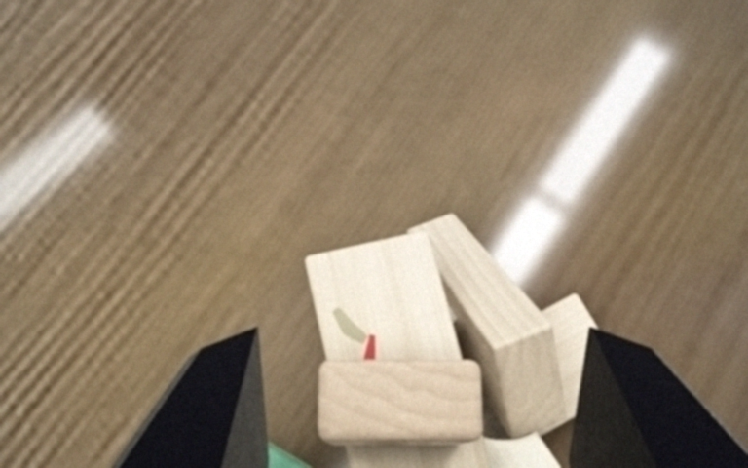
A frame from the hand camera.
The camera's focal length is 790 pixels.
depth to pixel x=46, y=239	230 millimeters
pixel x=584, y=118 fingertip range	154 millimeters
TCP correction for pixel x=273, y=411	left 34 millimeters, then down 69 millimeters
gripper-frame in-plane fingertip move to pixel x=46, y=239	left 102 millimeters, then down 34 millimeters
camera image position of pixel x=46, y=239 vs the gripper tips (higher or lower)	higher
